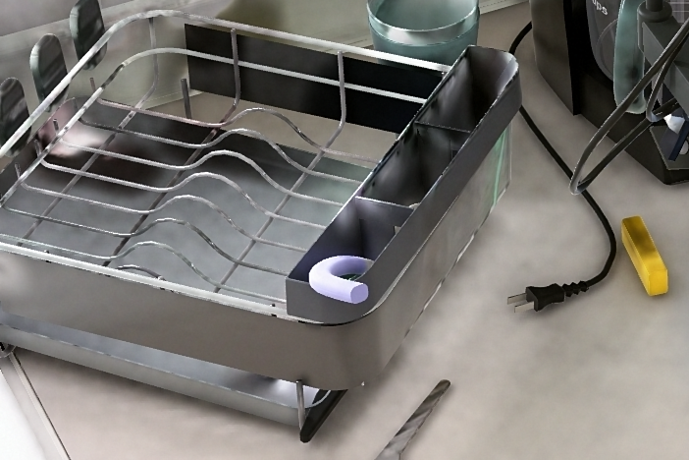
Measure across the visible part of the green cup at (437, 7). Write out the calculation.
Physical size ≈ 9.0 cm
Edges: (367, 7), (477, 7)
Size in pixels = 477 - 367 = 110 px
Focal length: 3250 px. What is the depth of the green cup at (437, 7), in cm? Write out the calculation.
Depth = focal length × physical size / size in pixels = 3250 × 9.0 / 110 = 265.9 cm
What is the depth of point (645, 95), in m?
2.554
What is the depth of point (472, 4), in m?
2.578
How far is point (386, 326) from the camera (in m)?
2.330
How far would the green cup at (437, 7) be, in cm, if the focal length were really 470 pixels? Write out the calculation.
Depth = focal length × physical size / size in pixels = 470 × 9.0 / 110 = 38.5 cm
